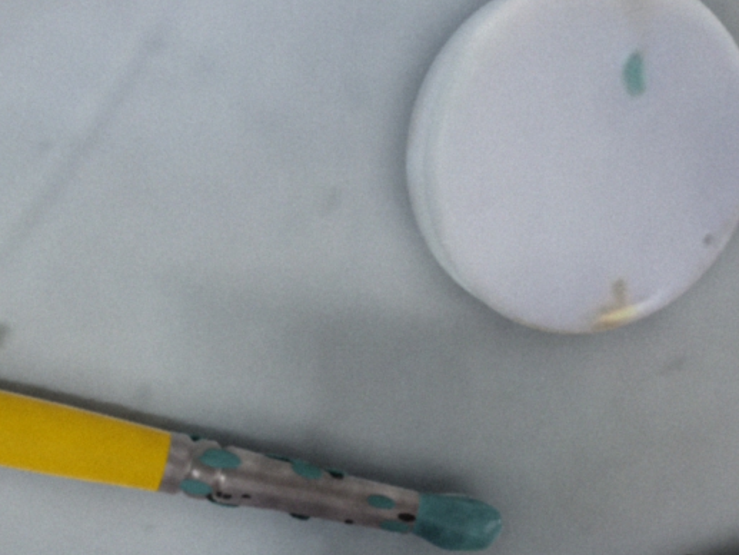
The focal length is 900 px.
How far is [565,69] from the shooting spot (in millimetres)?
168

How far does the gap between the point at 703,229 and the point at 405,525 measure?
86mm

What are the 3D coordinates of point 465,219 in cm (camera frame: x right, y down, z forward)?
(1.8, -1.1, 17.0)

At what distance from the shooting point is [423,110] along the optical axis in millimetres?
172

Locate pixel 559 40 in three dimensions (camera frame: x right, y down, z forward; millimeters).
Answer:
(34, -42, 167)

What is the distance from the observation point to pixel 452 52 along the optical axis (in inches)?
6.69

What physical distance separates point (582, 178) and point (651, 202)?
0.051 ft

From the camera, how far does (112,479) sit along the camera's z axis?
17.0cm

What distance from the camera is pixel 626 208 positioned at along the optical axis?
0.579ft

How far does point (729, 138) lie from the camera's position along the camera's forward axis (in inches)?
7.01

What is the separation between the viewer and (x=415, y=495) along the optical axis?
0.189 m

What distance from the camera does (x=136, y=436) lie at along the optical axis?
17.1cm
